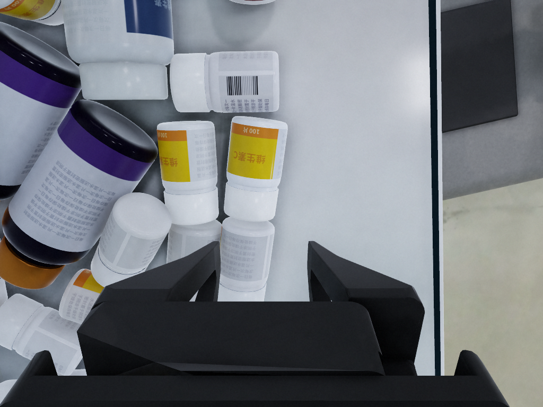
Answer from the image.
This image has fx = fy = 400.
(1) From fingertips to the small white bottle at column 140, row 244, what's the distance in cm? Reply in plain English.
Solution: I estimate 6.5 cm.
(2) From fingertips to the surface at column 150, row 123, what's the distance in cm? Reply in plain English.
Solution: I estimate 10.6 cm.
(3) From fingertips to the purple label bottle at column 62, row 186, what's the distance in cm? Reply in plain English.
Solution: I estimate 10.1 cm.
